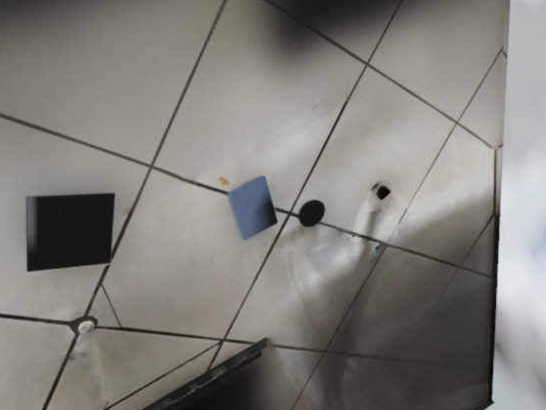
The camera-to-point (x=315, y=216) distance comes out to 106 cm.
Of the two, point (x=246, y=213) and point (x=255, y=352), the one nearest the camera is point (x=246, y=213).
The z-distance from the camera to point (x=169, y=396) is 108 cm.
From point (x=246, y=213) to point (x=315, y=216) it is 16 cm.
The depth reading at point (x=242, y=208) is 96 cm.
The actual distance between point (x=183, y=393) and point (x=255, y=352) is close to 18 cm.
